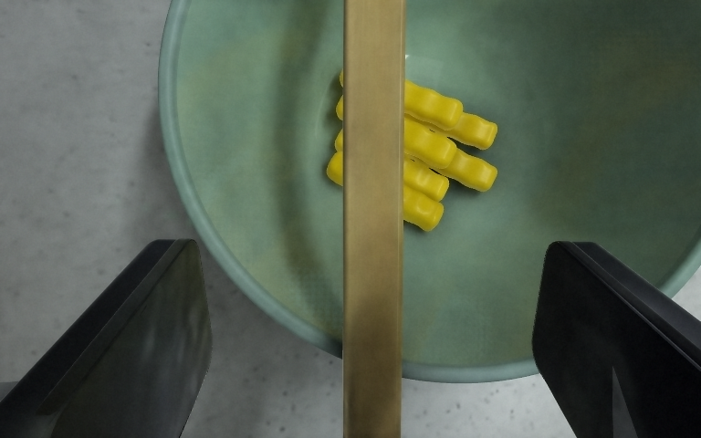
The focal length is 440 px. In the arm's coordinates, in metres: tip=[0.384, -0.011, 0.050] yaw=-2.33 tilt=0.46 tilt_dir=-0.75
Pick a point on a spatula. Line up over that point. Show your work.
Spatula: at (381, 45)
Spot straight below the gripper: (369, 273)
Error right in the image ~ 0.004 m
Error up in the image ~ 0.059 m
Image right, in the arm's axes = (cos(yaw), sin(yaw)) = (cos(-2.33), sin(-2.33)) = (-0.688, -0.725)
Image up, in the arm's axes = (-sin(yaw), cos(yaw)) = (0.725, -0.688)
Move = error right * image right + error up * image up = 0.004 * (-0.688, -0.725) + 0.059 * (0.725, -0.688) = (0.040, -0.043) m
Target = tip + move = (0.384, -0.011) + (0.040, -0.043) = (0.424, -0.054) m
Length of the move = sqrt(0.040**2 + (-0.043)**2) = 0.059 m
Lined up to begin with (within 0.02 m)? 0.059 >= 0.02, so no
